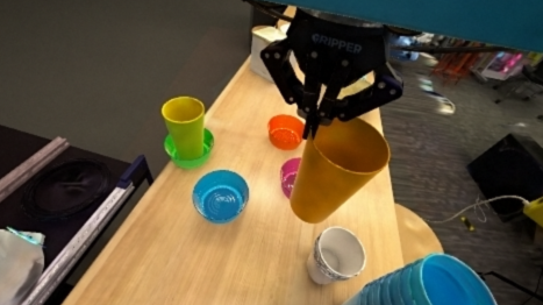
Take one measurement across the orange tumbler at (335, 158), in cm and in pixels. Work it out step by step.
Physical size ≈ 15.3 cm
Edges: (289, 199), (373, 126)
Size in pixels = √((373 − 289)² + (199 − 126)²) = 111 px
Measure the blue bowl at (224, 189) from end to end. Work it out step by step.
Physical size ≈ 11.7 cm
Edges: (203, 177), (239, 213)
Size in pixels = √((239 − 203)² + (213 − 177)²) = 51 px
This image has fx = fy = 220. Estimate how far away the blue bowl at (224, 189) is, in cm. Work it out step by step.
Distance from the camera = focal length × physical size ÷ size in pixels = 220 × 11.7 ÷ 51 = 50.5 cm
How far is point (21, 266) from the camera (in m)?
0.419
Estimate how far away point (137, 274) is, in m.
0.398
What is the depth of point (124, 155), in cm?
165.8
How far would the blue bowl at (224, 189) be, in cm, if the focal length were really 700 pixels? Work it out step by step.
Distance from the camera = focal length × physical size ÷ size in pixels = 700 × 11.7 ÷ 51 = 160.6 cm
